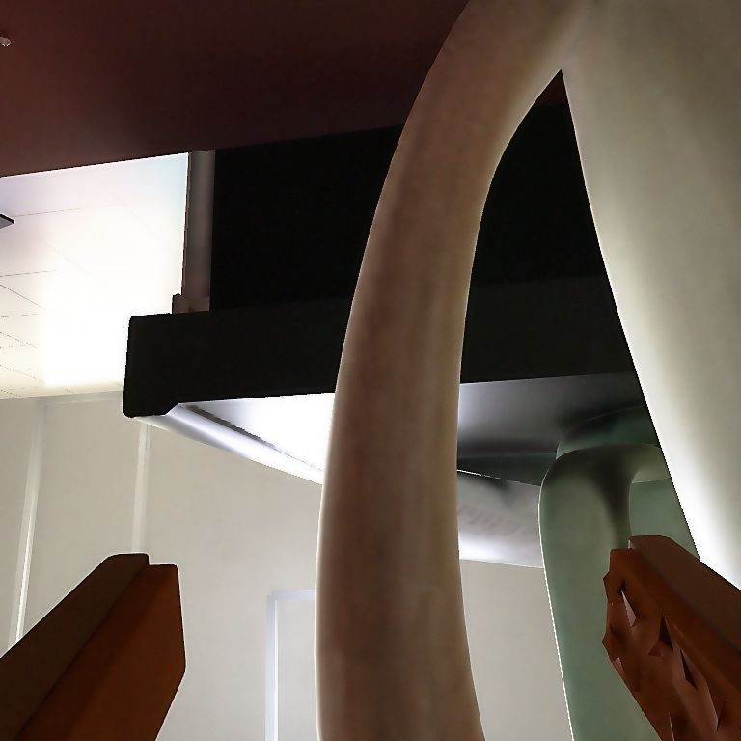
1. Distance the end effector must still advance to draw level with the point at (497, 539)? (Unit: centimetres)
31.3 cm
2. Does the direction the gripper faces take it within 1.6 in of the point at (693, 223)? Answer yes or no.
No
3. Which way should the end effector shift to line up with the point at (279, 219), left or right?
Left
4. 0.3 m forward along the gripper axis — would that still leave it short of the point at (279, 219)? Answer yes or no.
No
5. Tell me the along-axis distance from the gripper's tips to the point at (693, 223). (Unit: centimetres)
2.4 cm
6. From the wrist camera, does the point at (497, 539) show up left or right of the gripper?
Right
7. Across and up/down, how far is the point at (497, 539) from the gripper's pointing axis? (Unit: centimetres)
Right by 8.5 cm; down by 13.7 cm
